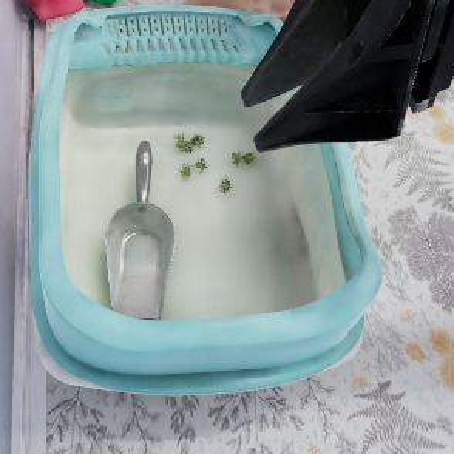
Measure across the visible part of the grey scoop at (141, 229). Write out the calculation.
True size ≈ 8.1 cm
Opposite edges: (106, 227), (174, 231)
Size in the image = √((174 - 106)² + (231 - 227)²) = 68 px
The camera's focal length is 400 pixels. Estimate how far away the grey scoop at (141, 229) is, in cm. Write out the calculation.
Depth = focal length × true size / size in the image = 400 × 8.1 / 68 = 47.6 cm
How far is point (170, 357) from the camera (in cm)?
31.5
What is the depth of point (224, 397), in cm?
44.9
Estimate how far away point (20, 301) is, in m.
0.49
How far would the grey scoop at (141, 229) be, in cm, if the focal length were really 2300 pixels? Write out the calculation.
Depth = focal length × true size / size in the image = 2300 × 8.1 / 68 = 274.0 cm
